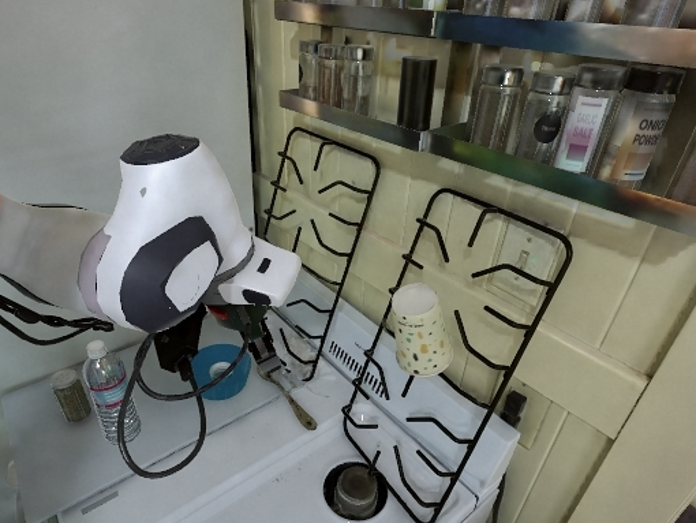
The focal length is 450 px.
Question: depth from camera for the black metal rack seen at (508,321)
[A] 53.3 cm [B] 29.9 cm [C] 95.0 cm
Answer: A

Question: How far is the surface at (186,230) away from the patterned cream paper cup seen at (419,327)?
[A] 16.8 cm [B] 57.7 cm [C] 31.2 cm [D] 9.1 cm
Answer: C

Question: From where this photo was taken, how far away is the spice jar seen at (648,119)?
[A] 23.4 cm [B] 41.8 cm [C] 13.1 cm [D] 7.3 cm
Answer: B

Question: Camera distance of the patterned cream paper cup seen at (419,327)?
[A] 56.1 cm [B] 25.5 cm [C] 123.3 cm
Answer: A

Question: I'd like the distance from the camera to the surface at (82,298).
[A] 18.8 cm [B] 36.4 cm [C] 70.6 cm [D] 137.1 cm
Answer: B

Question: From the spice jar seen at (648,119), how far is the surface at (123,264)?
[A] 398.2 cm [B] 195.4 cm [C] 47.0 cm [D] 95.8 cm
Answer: C

